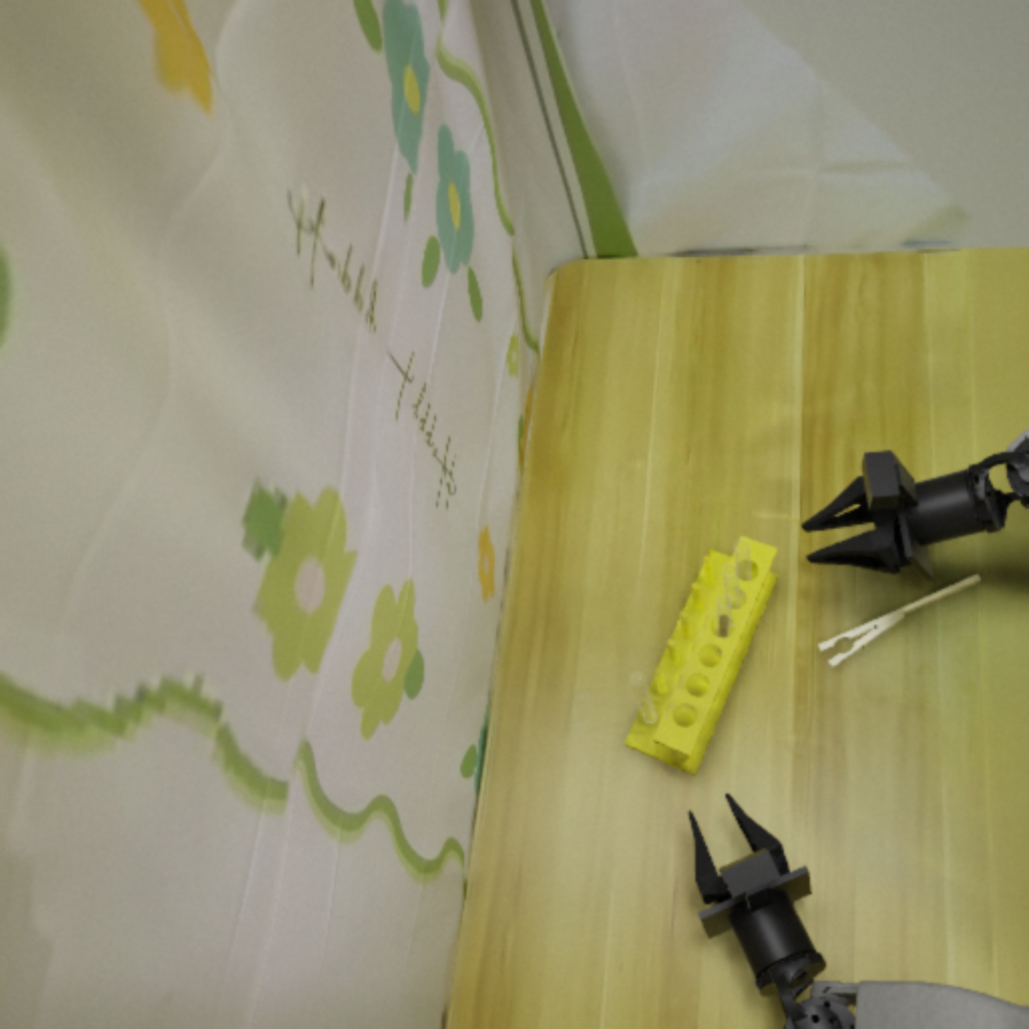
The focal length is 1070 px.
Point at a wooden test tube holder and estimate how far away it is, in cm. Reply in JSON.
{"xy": [891, 618], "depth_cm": 110.5}
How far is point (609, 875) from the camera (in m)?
1.065
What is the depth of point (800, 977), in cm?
91.4
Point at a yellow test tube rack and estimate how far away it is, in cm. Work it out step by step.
Location: (684, 720)
Edges: (671, 635), (741, 664)
Size in the image = sqrt((741 - 671)^2 + (664 - 635)^2) = 76 px
Actual size: about 7.9 cm
Distance from the camera = focal length * actual size / size in the image = 1070 * 7.9 / 76 = 111.2 cm
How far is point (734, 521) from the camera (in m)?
1.193
